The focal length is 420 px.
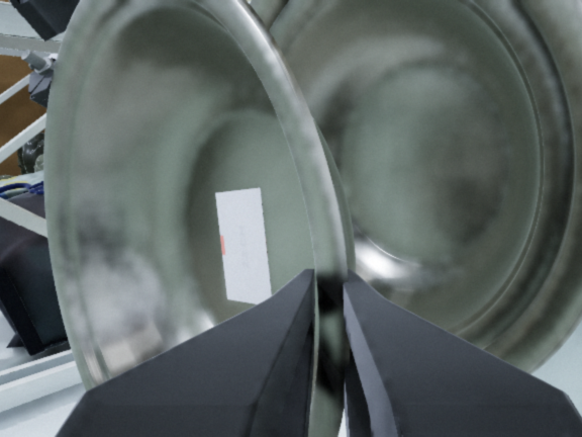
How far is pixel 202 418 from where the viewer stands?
0.134 feet

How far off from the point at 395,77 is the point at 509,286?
15.2 centimetres

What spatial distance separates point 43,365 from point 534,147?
70.9 cm

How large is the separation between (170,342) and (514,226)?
19.7 cm

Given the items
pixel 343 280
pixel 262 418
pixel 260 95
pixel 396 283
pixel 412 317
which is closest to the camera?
pixel 262 418

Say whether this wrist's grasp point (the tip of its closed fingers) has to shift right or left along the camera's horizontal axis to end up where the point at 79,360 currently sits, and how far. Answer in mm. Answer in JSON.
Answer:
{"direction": "left", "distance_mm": 123}

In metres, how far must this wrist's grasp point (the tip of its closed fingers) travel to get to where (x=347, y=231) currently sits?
0.021

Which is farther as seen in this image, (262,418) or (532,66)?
(532,66)

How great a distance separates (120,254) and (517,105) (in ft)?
0.756

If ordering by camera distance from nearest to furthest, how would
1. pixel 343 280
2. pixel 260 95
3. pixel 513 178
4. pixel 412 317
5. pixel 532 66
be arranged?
pixel 412 317 → pixel 343 280 → pixel 532 66 → pixel 260 95 → pixel 513 178

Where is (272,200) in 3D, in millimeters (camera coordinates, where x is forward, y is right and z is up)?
(196, -8, 8)

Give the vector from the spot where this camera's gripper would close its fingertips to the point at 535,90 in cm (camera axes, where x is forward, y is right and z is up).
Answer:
(3.3, 8.1, 6.8)

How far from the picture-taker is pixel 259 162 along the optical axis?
0.200 meters

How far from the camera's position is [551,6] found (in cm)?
13.6

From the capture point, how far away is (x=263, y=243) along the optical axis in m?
0.204

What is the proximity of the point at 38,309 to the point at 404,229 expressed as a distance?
63.6 centimetres

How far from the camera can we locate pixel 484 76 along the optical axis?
0.699 feet

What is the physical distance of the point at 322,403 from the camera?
10.4 cm

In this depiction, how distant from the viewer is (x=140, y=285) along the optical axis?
0.259 metres

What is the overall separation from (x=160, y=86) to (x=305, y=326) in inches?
6.67

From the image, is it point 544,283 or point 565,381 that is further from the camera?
point 565,381

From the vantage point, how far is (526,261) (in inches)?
6.40

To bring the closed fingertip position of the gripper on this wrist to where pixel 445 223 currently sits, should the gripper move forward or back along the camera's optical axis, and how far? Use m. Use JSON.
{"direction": "forward", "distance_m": 0.133}

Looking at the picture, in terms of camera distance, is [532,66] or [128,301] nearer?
[532,66]

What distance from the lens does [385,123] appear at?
275mm

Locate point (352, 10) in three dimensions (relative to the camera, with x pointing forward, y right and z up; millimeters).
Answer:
(238, 35, 117)

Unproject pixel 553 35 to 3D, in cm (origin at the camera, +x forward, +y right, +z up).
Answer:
(13.7, 8.9, 6.2)
